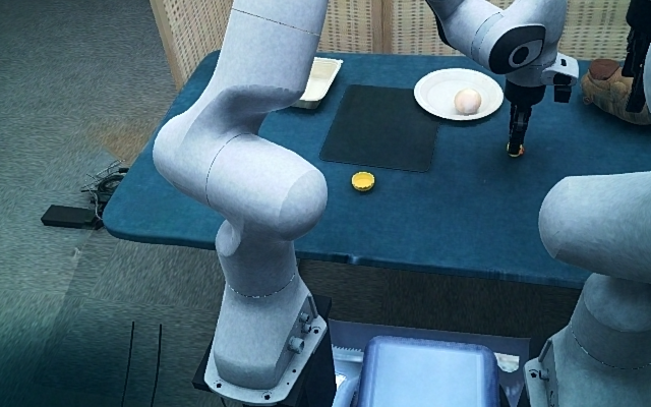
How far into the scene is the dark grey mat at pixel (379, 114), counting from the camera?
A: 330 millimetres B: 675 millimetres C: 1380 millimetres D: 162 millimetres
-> C
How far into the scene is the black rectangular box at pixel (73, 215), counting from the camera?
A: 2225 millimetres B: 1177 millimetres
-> A
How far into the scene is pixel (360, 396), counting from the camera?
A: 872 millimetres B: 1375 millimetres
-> A
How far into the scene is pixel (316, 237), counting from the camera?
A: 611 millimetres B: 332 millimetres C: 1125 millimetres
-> C
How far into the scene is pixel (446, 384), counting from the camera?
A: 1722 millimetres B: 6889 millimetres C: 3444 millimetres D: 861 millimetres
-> D
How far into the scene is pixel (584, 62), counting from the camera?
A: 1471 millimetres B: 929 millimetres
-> A
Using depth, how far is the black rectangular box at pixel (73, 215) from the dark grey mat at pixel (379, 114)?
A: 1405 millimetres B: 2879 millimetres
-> A
